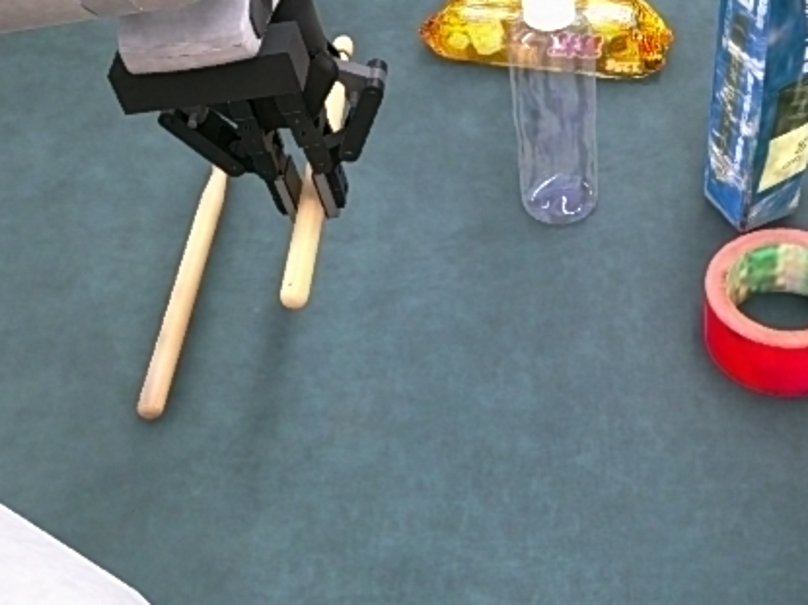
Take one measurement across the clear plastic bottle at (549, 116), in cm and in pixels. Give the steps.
Real size ≈ 5.4 cm
Opposite edges: (514, 120), (595, 113)
Size in pixels = sqrt((595 - 514)^2 + (120 - 113)^2) = 81 px
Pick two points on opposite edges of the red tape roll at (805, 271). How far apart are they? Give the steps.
Real size ≈ 10.9 cm
Opposite edges: (786, 230), (786, 394)
Size in pixels = 394 - 230 = 164 px
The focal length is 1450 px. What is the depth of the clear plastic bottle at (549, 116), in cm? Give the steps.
Depth = focal length * real size / size in pixels = 1450 * 5.4 / 81 = 96.7 cm
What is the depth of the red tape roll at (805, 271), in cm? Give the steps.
Depth = focal length * real size / size in pixels = 1450 * 10.9 / 164 = 96.4 cm
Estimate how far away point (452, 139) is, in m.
1.09
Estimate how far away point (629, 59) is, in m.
1.13
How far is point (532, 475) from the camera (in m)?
0.86
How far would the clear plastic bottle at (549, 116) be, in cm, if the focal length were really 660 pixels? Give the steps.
Depth = focal length * real size / size in pixels = 660 * 5.4 / 81 = 44.0 cm
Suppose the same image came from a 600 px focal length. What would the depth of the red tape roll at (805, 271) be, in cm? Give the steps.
Depth = focal length * real size / size in pixels = 600 * 10.9 / 164 = 39.9 cm
